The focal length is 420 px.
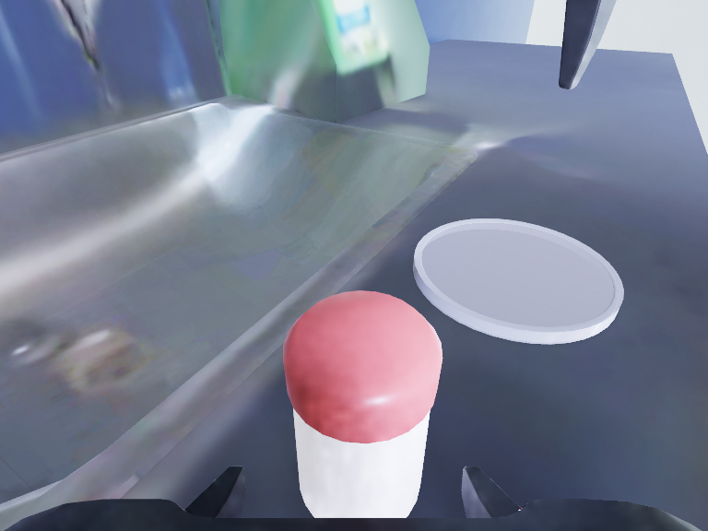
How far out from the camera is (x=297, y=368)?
100mm

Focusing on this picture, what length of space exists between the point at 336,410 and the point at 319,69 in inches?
19.00

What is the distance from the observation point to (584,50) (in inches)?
5.02

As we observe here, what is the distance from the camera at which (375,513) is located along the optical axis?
4.73 inches

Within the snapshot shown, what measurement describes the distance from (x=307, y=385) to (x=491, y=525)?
0.080 meters

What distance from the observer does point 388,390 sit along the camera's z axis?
0.308ft

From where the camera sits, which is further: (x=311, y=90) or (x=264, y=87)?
(x=264, y=87)

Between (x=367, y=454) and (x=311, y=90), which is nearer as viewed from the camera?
(x=367, y=454)

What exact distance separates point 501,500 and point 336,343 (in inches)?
2.28

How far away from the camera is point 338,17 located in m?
0.482

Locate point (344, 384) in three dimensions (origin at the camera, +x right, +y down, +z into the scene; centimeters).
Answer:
(-0.2, 2.7, 9.4)

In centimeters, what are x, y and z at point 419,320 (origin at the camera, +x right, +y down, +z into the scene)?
(1.8, 1.5, 11.1)

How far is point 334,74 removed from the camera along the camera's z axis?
48.4 centimetres

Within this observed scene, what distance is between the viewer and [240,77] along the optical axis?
1.985ft

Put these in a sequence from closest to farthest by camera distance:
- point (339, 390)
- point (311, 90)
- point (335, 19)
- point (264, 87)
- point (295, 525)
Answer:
point (295, 525) → point (339, 390) → point (335, 19) → point (311, 90) → point (264, 87)

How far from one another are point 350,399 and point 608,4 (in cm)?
13.8

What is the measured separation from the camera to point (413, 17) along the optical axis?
0.592m
